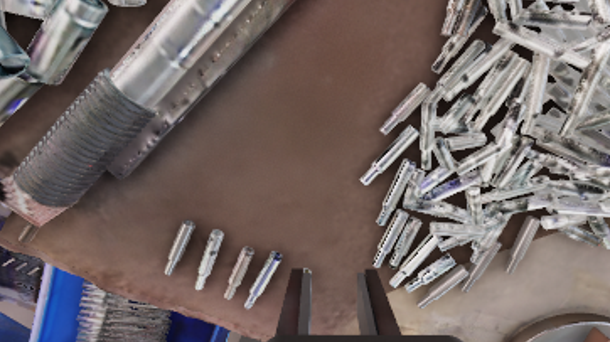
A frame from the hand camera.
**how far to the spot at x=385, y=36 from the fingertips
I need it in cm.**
The straight-line distance between the gripper tips and the spot at x=385, y=36 is 15.6 centimetres.

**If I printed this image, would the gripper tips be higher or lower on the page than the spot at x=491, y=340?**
In the image, the gripper tips appear higher than the spot at x=491, y=340.

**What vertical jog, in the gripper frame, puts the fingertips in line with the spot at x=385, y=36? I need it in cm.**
The up/down move of the end effector in its own frame that lines it up with the spot at x=385, y=36 is 9.8 centimetres up.

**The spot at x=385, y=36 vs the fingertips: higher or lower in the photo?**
The spot at x=385, y=36 is higher in the photo.

